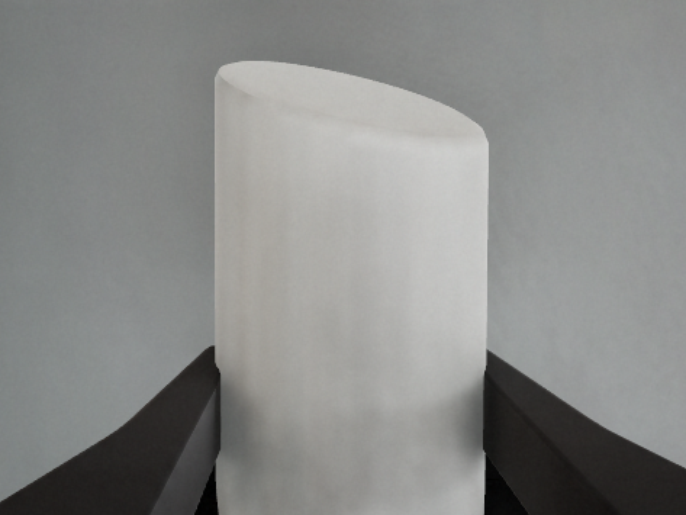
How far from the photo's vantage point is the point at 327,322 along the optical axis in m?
0.092

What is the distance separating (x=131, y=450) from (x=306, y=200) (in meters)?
0.032

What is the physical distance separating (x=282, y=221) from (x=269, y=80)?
2.1 centimetres

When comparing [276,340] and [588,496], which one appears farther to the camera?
[276,340]

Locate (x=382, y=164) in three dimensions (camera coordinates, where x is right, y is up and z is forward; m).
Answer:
(0.004, 0.010, 0.092)

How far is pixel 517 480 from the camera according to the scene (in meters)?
0.091

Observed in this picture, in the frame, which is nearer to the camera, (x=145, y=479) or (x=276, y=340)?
(x=145, y=479)

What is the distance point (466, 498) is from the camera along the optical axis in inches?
3.92

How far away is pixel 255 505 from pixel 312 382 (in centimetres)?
1.6

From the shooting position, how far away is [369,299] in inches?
3.62

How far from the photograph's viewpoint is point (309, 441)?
9.3 cm

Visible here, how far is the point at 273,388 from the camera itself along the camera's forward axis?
9.5 cm

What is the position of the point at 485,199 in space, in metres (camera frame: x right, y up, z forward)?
(0.017, 0.007, 0.102)

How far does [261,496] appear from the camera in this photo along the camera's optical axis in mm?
96

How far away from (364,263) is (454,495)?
29 mm

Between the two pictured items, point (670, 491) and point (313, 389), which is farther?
point (313, 389)

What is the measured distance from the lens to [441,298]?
95 millimetres

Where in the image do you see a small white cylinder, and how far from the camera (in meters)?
(354, 203), 0.091 meters
